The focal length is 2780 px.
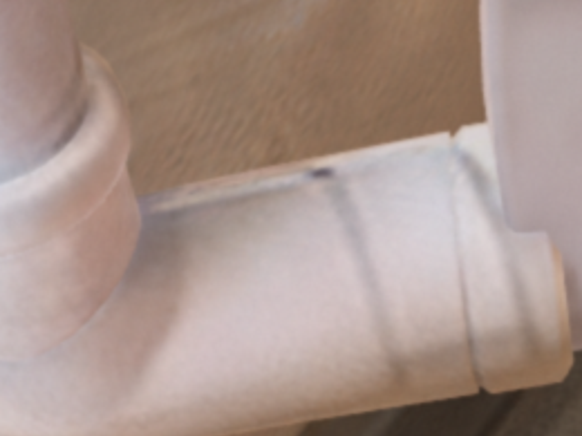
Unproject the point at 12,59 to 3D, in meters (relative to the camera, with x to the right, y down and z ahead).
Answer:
(-0.026, -0.015, 0.259)

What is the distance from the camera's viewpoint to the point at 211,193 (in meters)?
0.295

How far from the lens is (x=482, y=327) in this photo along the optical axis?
28.9cm

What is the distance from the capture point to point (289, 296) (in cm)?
28.8

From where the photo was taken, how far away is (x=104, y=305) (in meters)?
0.289

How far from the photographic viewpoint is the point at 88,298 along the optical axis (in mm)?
286

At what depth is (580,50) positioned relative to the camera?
0.273m

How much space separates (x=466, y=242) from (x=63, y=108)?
0.046m

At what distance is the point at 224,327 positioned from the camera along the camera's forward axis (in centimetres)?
28.9

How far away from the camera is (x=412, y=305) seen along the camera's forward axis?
0.946ft

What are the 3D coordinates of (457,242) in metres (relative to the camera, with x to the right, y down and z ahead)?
(0.017, 0.003, 0.289)

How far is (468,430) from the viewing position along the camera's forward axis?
1.640 feet

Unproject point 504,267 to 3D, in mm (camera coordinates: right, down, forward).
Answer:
(22, 5, 287)
